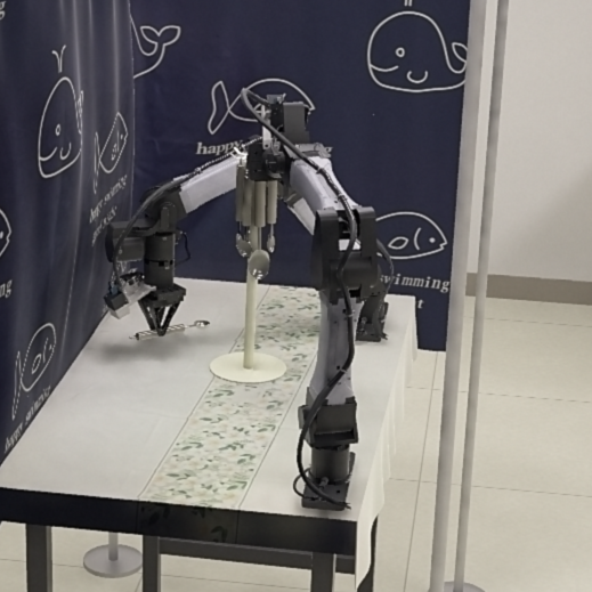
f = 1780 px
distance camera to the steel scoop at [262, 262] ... 327 centimeters
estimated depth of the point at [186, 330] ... 352 centimeters
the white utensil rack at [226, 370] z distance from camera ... 333 centimeters
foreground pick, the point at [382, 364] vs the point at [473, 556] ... the point at [382, 364]
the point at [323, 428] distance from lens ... 286 centimeters
